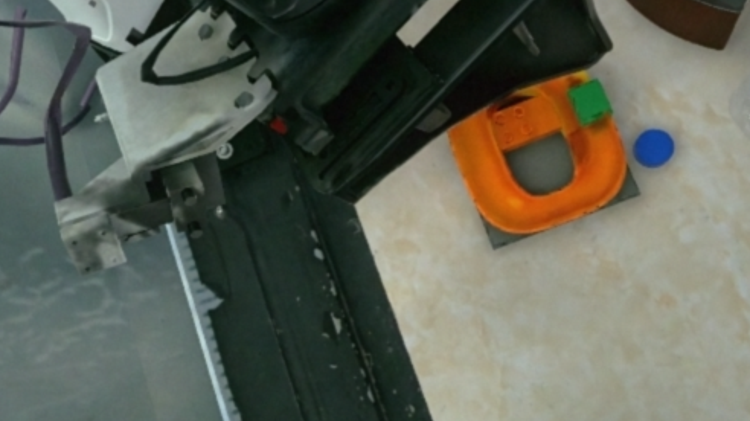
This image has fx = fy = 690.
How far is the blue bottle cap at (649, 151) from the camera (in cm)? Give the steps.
True size: about 3.2 cm
Edge pixels: (638, 162), (667, 134)
Apparent size = sqrt((667 - 638)^2 + (162 - 134)^2) = 40 px
Distance from the camera = focal length * true size / apparent size = 690 * 3.2 / 40 = 55.2 cm
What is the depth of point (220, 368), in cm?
59.6
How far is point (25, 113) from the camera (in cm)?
68.8
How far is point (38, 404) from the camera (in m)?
0.628
